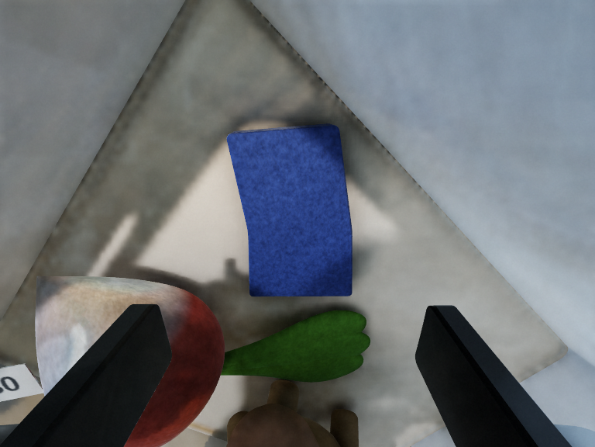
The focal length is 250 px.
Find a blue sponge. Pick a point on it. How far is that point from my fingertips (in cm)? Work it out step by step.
Where the fingertips would meet: pixel (292, 310), depth ≈ 8.0 cm
Blue sponge: pixel (312, 180), depth ≈ 11.8 cm
Forward = object depth − fingertip depth = 11.8 − 8.0 = 3.8 cm
Right of the fingertips ≈ 0.9 cm
Down from the fingertips ≈ -4.8 cm
Straight-line distance = √(forward² + right² + down²) = √(3.8² + 0.9² + (-4.8)²) = 6.2 cm
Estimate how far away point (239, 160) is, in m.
0.112
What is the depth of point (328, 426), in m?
0.236
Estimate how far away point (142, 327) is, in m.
0.061
